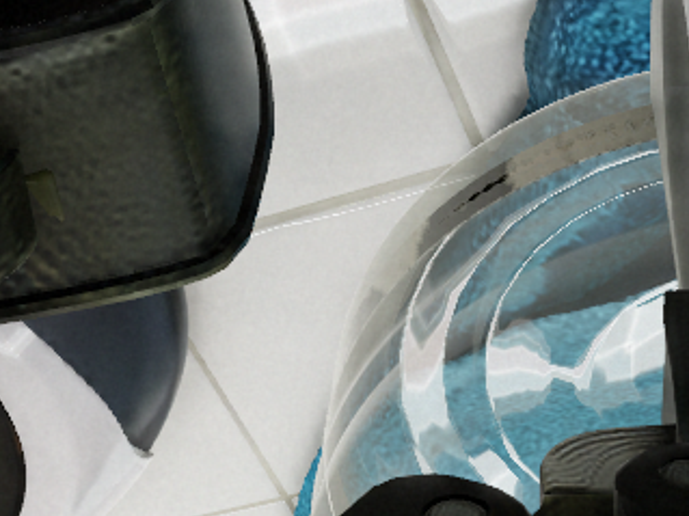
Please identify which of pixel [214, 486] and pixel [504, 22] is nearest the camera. pixel [504, 22]
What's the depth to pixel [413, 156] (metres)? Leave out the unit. 0.464
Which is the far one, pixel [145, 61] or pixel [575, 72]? pixel [575, 72]
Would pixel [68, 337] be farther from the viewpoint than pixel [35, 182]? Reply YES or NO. YES
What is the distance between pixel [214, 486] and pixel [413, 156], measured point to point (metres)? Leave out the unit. 0.154
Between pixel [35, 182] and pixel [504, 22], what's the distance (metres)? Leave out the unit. 0.209
